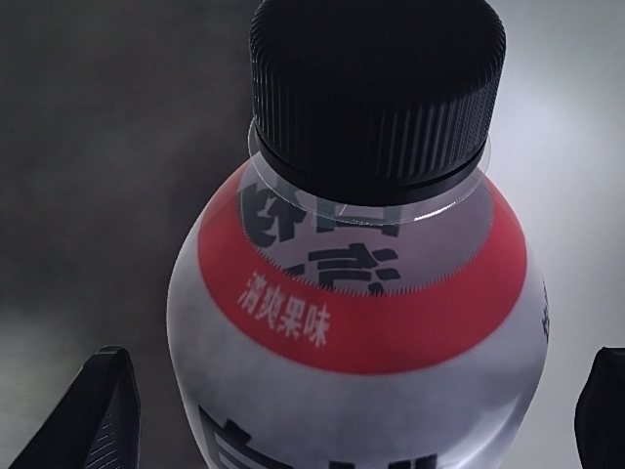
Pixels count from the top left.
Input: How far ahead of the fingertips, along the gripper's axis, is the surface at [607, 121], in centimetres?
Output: 9.1
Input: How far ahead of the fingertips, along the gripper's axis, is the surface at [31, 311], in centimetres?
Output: 0.9
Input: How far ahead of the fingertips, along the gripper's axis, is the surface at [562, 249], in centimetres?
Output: 10.0
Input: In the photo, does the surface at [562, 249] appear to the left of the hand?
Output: no
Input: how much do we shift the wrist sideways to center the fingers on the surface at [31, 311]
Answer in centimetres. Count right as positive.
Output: -6.2
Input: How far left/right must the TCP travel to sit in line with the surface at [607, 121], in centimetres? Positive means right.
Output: 7.5
